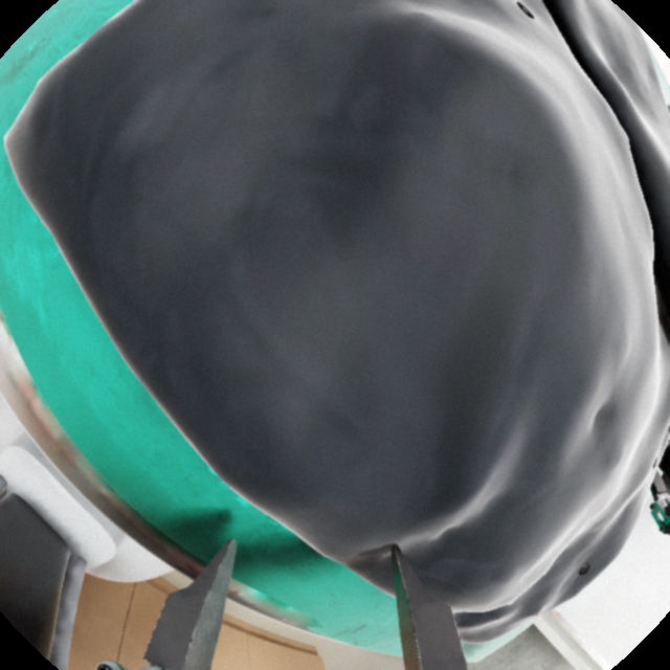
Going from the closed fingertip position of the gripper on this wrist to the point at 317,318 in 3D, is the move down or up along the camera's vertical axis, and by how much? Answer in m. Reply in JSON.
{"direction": "up", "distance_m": 0.083}

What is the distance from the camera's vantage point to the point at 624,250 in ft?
0.25

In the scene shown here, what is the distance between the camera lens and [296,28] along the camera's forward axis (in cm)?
5.3

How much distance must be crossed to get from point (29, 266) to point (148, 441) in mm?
92

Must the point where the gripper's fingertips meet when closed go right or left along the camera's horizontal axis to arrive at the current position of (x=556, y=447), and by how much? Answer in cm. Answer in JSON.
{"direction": "right", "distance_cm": 8.6}

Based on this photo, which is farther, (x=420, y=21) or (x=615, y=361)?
(x=615, y=361)

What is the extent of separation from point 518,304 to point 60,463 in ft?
0.65

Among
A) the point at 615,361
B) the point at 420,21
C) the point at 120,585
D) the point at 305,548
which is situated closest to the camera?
the point at 420,21

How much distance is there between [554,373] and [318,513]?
0.08 meters

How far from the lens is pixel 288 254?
2.59 inches

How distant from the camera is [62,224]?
0.06 metres

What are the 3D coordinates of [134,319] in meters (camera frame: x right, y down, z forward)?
(-0.053, -0.004, 0.066)

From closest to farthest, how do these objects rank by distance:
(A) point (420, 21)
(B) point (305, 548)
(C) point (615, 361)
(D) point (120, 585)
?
(A) point (420, 21)
(C) point (615, 361)
(B) point (305, 548)
(D) point (120, 585)

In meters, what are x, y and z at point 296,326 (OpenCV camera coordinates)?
(-0.008, -0.002, 0.065)

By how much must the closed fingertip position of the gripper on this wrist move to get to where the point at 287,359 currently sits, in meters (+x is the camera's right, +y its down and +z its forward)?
(-0.002, -0.074, -0.030)

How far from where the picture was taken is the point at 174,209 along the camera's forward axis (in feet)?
0.21

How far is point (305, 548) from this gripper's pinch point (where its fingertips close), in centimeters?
4.3

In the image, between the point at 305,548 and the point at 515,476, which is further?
the point at 305,548

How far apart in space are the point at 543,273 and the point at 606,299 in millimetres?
37

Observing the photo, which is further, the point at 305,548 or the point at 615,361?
the point at 305,548

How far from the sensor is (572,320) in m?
0.07

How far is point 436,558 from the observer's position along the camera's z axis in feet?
0.33

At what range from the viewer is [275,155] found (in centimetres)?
6.4

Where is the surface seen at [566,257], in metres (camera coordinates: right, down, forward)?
(0.062, -0.021, 0.062)

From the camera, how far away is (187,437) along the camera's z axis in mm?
73

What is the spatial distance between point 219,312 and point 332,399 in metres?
0.03

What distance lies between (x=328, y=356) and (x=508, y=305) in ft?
0.15
